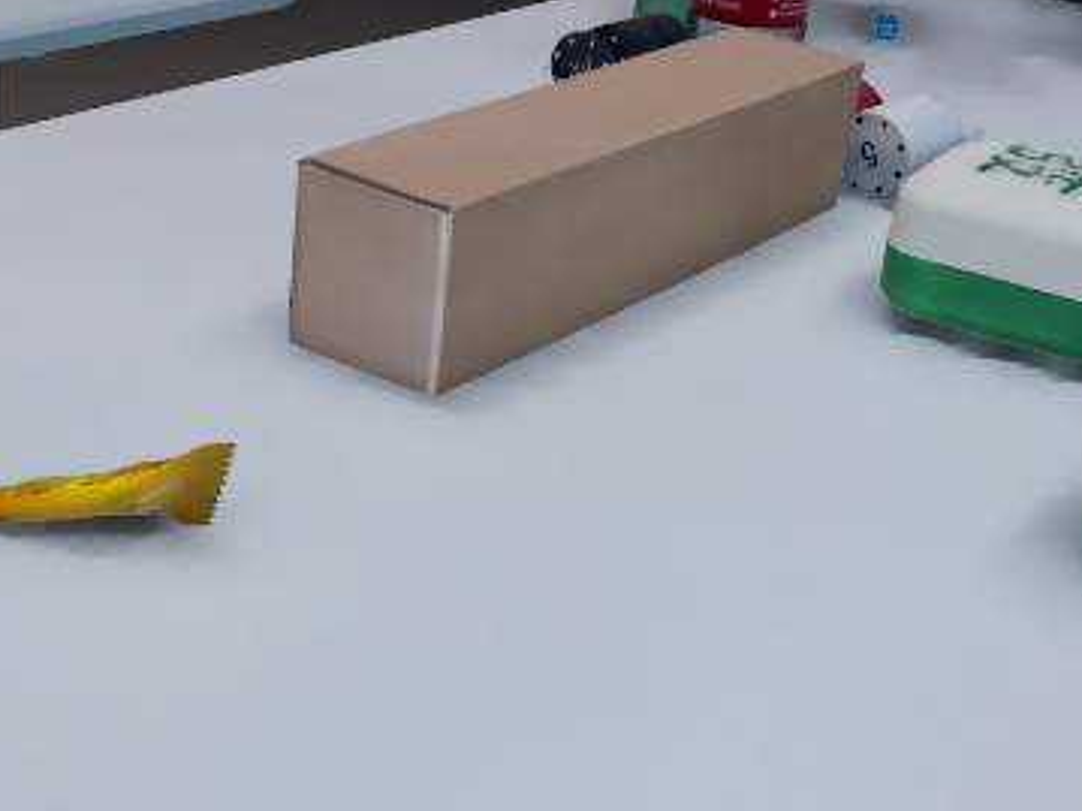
how wide would u say the brown rectangular box at <462, 263> is
93 mm
Farther one, the brown rectangular box at <462, 263> or the snack bar?
the brown rectangular box
How far from the snack bar at <176, 492> is the brown rectangular box at <462, 263>?
139 mm
